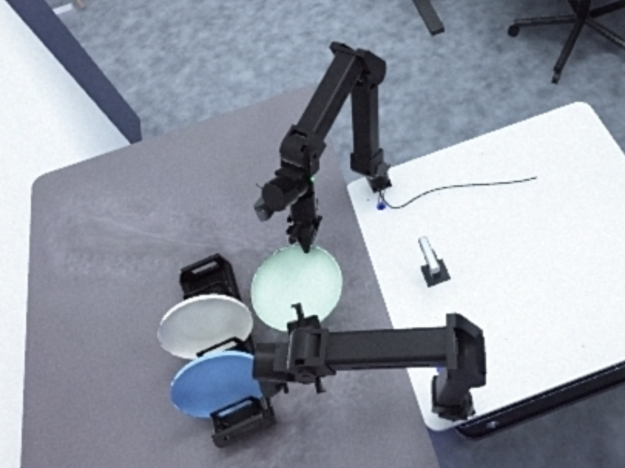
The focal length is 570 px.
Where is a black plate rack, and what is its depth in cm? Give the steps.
Position in the image: (256, 410)
Edge pixels: (214, 431), (271, 405)
Span in the image = sqrt((271 - 214)**2 + (431 - 405)**2) = 63 px
Physical span ~ 13.2 cm
Distance = focal length * physical span / span in the image = 570 * 13.2 / 63 = 119.4 cm
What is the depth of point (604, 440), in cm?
184.0
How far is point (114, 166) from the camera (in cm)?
170.8
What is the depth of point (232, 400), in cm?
126.8
